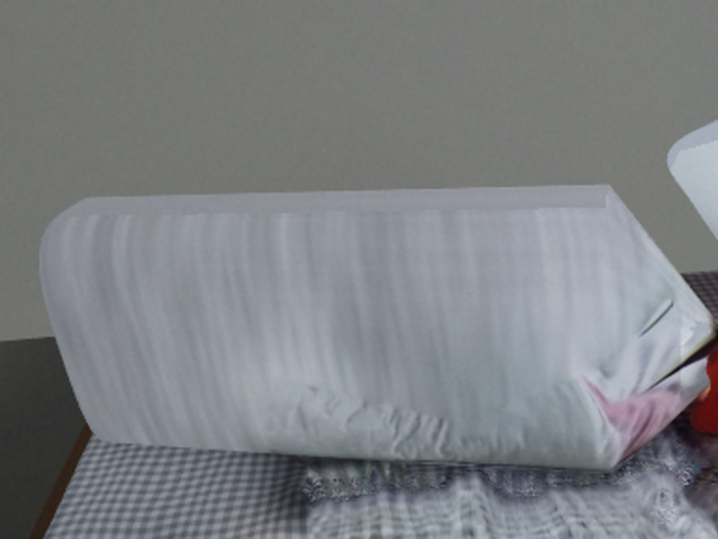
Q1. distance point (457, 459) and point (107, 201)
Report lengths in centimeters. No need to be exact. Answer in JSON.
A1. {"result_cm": 70}

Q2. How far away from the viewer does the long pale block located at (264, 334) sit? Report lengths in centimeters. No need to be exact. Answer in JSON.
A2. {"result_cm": 130}

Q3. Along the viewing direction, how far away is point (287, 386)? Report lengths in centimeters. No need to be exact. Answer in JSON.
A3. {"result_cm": 134}

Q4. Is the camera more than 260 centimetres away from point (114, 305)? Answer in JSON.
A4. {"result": false}

